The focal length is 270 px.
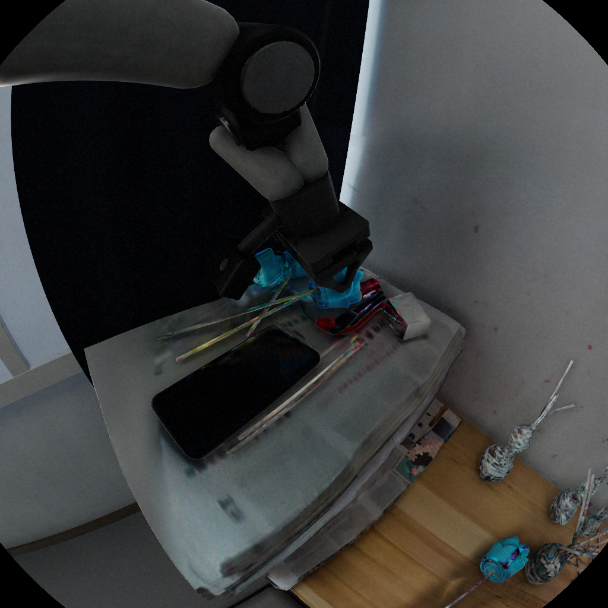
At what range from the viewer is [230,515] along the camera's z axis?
0.140m

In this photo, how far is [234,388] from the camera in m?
0.220

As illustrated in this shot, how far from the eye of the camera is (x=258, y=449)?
18.8 cm

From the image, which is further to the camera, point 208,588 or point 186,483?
point 186,483

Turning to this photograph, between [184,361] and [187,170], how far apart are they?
0.215m

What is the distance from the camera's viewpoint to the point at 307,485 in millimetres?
166

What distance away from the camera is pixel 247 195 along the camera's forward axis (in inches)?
14.03

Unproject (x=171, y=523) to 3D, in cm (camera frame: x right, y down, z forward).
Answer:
(-9.2, 15.2, 12.4)

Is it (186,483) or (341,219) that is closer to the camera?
(186,483)

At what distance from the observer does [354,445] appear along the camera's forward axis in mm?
201

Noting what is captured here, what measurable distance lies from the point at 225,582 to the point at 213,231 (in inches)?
14.34

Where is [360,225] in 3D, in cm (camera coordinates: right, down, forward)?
(4.9, -6.7, 21.9)

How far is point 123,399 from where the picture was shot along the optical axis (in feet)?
0.647

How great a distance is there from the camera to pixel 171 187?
10.57 inches

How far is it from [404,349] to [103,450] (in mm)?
713

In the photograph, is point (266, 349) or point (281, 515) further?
point (266, 349)

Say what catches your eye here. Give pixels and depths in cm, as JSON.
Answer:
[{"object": "long thin stick", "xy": [284, 304], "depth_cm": 32.7}, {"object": "woven gourd", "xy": [494, 467], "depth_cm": 27.6}, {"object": "paper rose", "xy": [335, 300], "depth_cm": 31.9}]

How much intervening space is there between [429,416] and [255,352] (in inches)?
13.10
